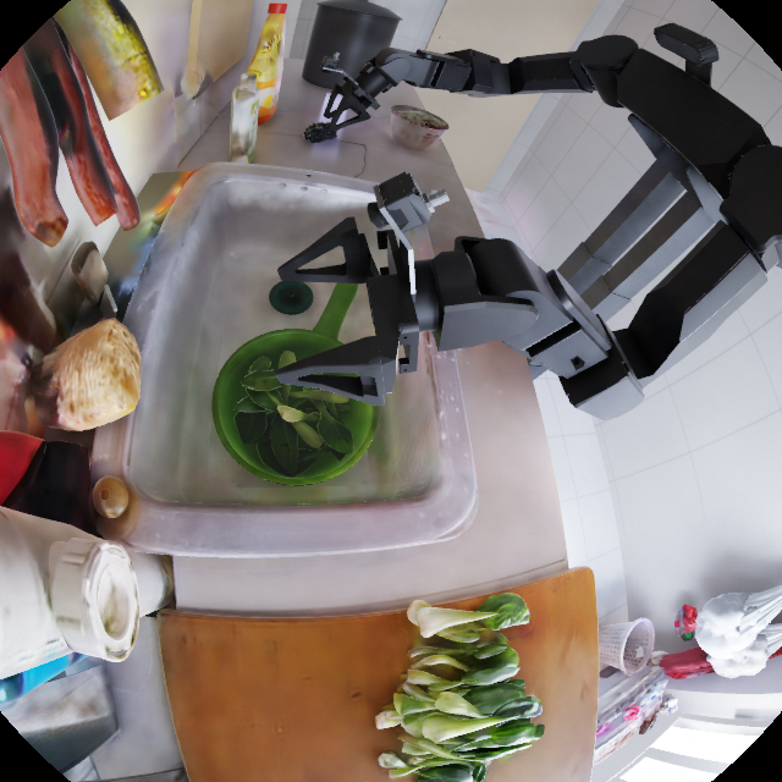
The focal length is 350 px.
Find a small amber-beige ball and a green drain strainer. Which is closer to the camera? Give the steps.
Small amber-beige ball: pixel (108, 496), depth: about 19.4 cm
Green drain strainer: pixel (284, 302), depth: about 50.8 cm
Comparison: 19.4 < 50.8
Closer: small amber-beige ball
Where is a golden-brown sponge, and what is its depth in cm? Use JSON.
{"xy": [108, 387], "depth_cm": 19.0}
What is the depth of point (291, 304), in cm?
51.0
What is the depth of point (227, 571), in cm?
25.5
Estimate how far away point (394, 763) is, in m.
0.185
